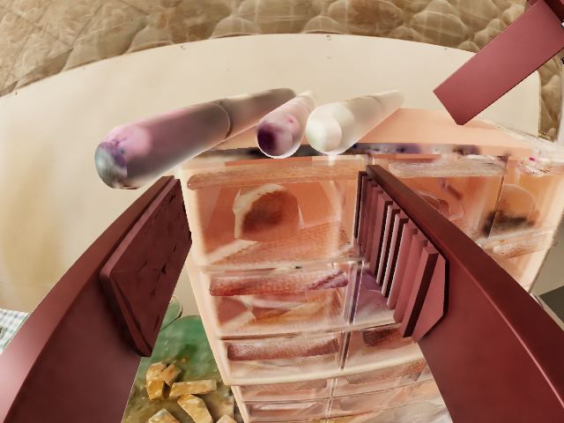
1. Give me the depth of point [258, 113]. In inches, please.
3.9 inches.
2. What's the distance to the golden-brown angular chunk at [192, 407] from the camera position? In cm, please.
20.6 centimeters.
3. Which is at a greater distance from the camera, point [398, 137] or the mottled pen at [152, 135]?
Point [398, 137].
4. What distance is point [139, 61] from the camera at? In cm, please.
39.7 centimeters.
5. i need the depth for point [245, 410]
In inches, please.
6.5 inches.
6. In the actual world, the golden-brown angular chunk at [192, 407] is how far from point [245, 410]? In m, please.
0.075 meters.
